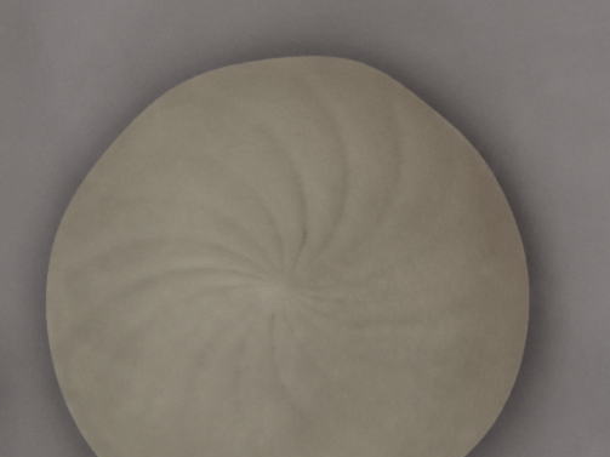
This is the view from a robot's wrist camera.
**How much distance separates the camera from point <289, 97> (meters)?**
0.192 meters.

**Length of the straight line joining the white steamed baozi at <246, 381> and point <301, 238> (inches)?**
0.8 inches.

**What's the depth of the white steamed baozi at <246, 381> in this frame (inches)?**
7.1 inches.

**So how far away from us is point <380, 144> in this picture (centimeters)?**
18.9 centimeters.

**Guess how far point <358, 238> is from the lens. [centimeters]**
18.0 centimeters.

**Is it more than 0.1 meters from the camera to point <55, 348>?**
Yes.

